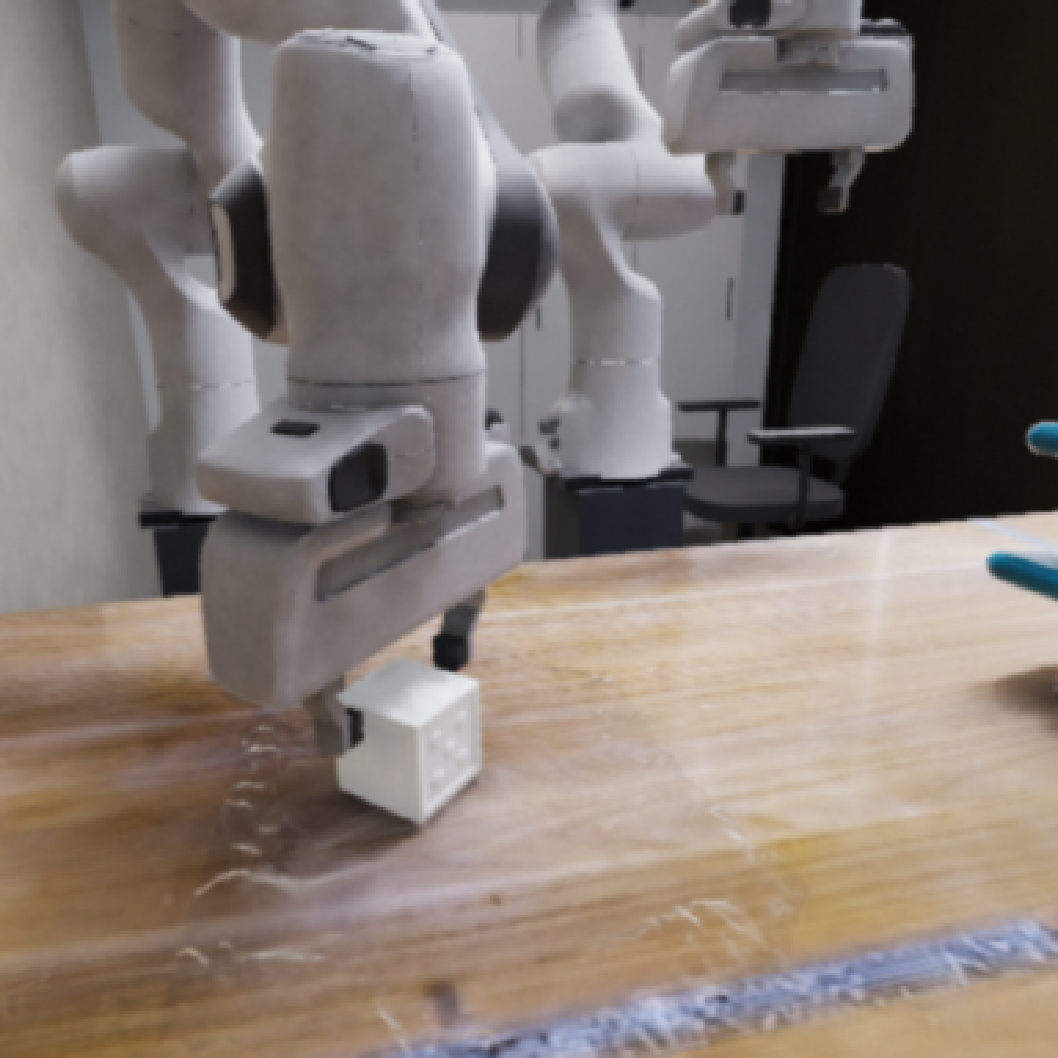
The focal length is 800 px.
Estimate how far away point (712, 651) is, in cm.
55.3
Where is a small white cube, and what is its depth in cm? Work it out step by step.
Position in the image: (409, 701)
Endpoints: (409, 659), (409, 818)
Size in pixels = 818 - 659 = 159 px
Physical size: about 8.1 cm
Depth = focal length * physical size / size in pixels = 800 * 8.1 / 159 = 40.8 cm
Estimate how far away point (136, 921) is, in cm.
33.5
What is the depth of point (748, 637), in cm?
57.1
